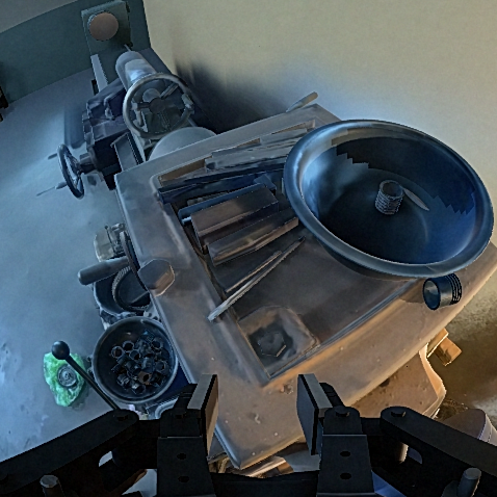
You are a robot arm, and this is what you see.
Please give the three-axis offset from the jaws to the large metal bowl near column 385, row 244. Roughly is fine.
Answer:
5 in to the right, 3 in up, 6 in forward.
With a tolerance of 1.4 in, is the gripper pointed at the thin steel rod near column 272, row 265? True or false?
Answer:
False.
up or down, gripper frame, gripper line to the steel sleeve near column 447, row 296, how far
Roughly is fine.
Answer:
1 in up.
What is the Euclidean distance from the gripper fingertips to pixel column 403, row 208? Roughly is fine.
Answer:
11 in.
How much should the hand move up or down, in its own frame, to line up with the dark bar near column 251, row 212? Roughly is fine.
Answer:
4 in up.
